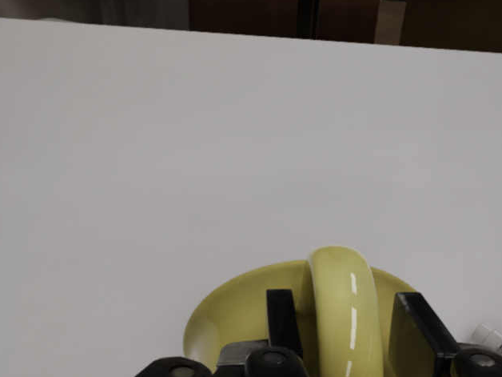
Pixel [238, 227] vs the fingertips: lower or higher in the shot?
Pixel [238, 227] is higher in the shot.
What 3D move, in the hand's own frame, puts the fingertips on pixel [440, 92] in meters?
Pixel [440, 92] is 0.137 meters right, 0.030 meters up and 0.366 meters forward.
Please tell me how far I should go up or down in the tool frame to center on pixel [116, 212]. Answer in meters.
In the gripper frame, the vertical correction needed to align with pixel [116, 212] is 0.027 meters down.
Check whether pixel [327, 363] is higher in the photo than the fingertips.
No.
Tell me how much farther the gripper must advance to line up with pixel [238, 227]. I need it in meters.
Estimated 0.196 meters.
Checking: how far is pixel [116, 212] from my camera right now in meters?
Approximately 0.377 meters.
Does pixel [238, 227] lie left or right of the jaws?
Looks like left.
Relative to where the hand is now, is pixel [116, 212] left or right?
Pretty sure it's left.
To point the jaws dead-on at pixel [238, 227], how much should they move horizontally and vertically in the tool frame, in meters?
In the gripper's frame, pointing the fingers straight at pixel [238, 227] calls for a shift of 0.030 meters left and 0.033 meters down.
